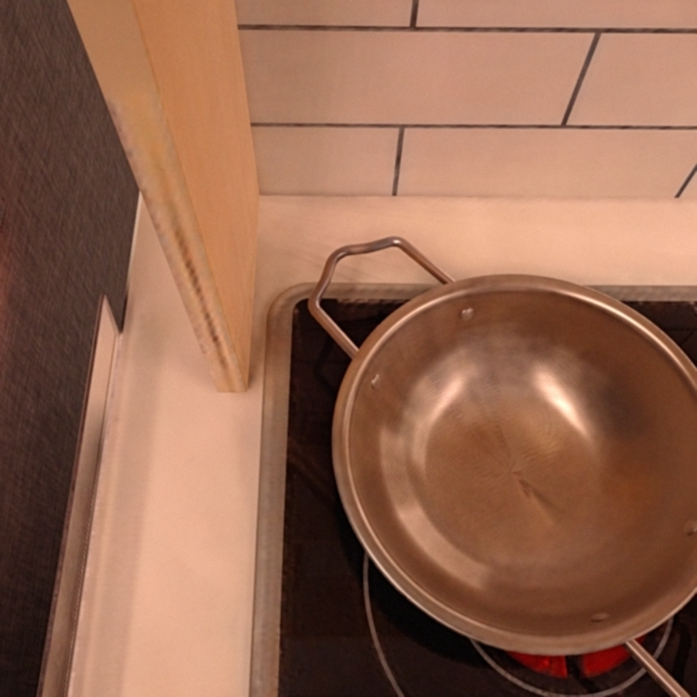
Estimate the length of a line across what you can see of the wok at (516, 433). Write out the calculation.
Real span: about 9.9 cm
Edge pixels: (463, 635), (557, 279)
Apparent span = sqrt((557 - 463)^2 + (635 - 279)^2) = 368 px
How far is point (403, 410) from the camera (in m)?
0.23
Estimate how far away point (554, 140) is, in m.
0.25
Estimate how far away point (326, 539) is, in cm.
21.7
